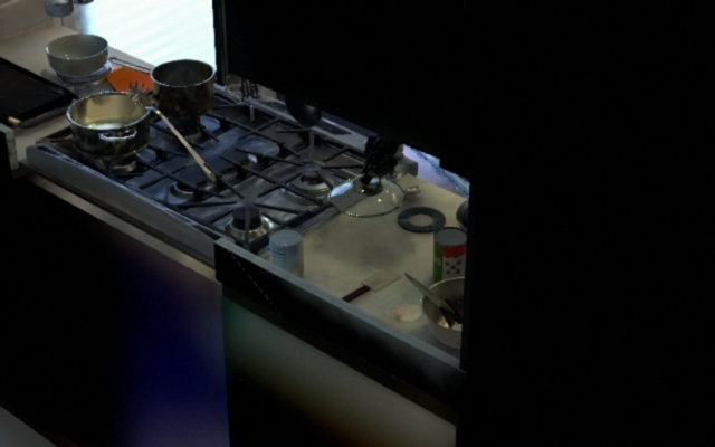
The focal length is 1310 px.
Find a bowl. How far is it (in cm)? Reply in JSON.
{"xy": [69, 51], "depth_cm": 379.4}
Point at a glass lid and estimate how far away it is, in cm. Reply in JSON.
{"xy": [350, 198], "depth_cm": 299.2}
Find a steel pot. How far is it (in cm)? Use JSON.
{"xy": [123, 134], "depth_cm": 325.2}
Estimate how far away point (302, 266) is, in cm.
288.3
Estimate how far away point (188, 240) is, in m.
2.991
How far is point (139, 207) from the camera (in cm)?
307.2
